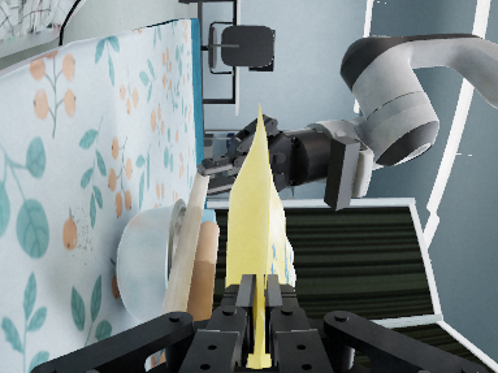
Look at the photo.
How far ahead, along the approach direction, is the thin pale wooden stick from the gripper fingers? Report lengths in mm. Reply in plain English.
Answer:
Counting only the direction the gripper points, the thin pale wooden stick is ahead of the jaw tips by 84 millimeters.
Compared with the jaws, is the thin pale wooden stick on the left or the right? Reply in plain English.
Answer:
To line up with the thin pale wooden stick, the gripper must shift left.
